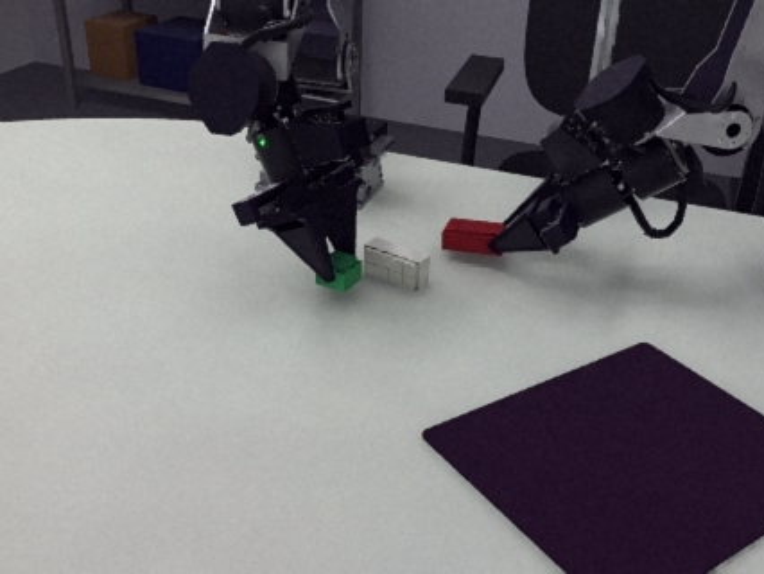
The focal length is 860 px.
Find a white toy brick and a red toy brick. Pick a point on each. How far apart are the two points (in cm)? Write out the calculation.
White toy brick: at (391, 262), depth: about 83.0 cm
Red toy brick: at (460, 239), depth: about 88.1 cm
Difference across the image: about 7.0 cm
Depth difference = 88.1 - 83.0 = 5.1 cm
Distance = sqrt(difference across the image^2 + depth difference^2) = sqrt(7.0^2 + 5.1^2) = 8.7 cm
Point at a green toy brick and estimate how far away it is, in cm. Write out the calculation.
Position in the image: (345, 266)
Edges: (335, 288), (346, 253)
Size in pixels = sqrt((346 - 335)^2 + (288 - 253)^2) = 37 px
Physical size: about 3.6 cm
Depth = focal length * physical size / size in pixels = 860 * 3.6 / 37 = 83.7 cm
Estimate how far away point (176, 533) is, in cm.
54.8
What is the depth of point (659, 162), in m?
0.775
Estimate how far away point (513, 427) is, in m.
0.661
